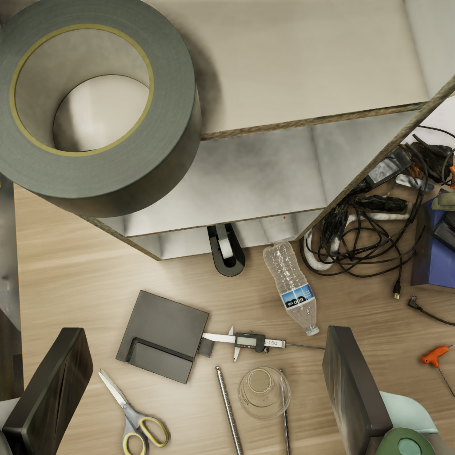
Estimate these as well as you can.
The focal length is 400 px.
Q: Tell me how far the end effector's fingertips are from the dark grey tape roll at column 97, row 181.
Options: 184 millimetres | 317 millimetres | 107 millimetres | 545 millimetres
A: 107 millimetres
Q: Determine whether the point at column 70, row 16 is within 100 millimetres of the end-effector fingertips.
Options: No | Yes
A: No
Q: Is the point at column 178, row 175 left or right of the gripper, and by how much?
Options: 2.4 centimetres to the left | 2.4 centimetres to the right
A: 2.4 centimetres to the left
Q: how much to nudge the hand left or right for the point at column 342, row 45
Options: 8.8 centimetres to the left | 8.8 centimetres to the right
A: 8.8 centimetres to the right
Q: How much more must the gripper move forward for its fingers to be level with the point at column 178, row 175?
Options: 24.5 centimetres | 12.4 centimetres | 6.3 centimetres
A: 12.4 centimetres
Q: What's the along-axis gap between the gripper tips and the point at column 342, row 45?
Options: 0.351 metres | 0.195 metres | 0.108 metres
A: 0.195 metres
